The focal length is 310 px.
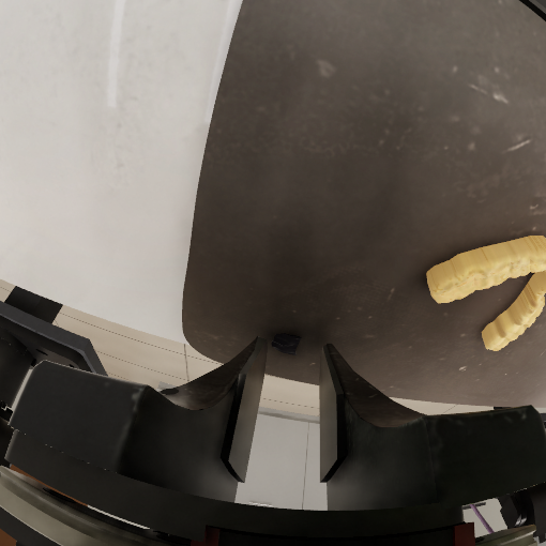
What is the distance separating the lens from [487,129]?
67 mm

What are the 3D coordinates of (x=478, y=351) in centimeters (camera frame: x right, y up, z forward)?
(11.7, -4.6, 14.4)

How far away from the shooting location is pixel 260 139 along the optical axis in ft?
0.271

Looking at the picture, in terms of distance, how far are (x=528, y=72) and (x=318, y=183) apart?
0.075m

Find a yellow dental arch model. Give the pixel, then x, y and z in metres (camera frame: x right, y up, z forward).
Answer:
[441,286], at (0.060, -0.005, 0.099)

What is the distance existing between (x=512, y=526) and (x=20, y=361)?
54.8 centimetres

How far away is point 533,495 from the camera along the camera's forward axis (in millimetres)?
188

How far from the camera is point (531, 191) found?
0.249ft

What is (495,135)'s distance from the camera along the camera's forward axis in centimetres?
6.7

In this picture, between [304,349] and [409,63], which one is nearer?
[409,63]

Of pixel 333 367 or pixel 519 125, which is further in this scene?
pixel 333 367

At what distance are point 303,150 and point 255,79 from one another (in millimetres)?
25

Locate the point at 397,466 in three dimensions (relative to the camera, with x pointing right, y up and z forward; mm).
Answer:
(18, -29, 37)

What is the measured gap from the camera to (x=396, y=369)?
0.538 ft

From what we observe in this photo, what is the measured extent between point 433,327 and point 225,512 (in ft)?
0.445

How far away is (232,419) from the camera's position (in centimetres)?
8.2

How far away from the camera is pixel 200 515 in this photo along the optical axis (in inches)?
0.93

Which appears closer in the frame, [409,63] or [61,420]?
[61,420]
